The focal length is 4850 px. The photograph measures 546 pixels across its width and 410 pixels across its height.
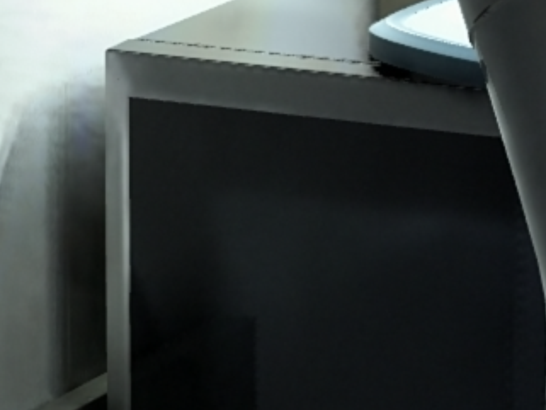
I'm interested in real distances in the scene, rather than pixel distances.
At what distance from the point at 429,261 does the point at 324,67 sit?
10.4 centimetres

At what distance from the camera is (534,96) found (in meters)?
1.385

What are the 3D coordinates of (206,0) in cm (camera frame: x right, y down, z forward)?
(-3.4, -10.3, 245.4)

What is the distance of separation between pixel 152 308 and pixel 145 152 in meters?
0.076

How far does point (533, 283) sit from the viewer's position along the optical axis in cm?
220.3

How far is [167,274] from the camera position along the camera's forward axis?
228.6 centimetres

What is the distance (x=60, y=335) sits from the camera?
7.702ft

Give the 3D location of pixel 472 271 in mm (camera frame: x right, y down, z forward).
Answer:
(91, 30, 2215)

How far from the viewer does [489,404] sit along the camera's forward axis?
7.303 ft

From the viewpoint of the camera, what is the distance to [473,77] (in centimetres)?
218.5

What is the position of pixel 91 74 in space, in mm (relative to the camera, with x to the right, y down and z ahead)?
(-88, -63, 2347)

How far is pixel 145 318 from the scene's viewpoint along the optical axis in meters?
2.296

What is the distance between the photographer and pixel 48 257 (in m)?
2.327

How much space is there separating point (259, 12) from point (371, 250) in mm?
183

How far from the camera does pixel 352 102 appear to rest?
2226 millimetres
